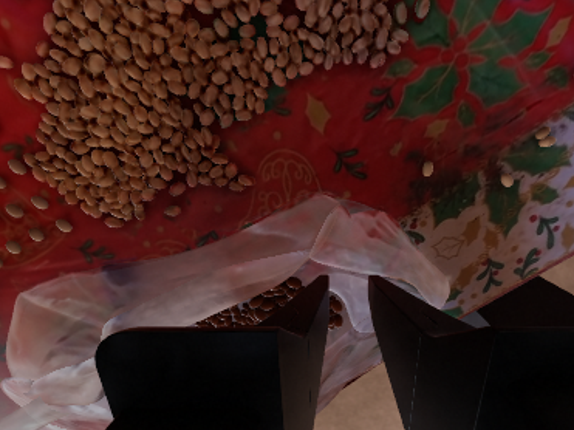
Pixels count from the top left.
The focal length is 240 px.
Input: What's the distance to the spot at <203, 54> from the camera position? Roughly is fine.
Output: About 0.14 m.
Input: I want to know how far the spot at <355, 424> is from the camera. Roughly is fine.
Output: About 1.15 m.
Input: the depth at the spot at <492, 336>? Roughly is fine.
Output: About 0.03 m.
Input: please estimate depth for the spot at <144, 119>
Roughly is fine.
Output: About 0.16 m.
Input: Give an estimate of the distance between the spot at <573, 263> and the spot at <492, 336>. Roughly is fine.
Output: About 1.43 m.
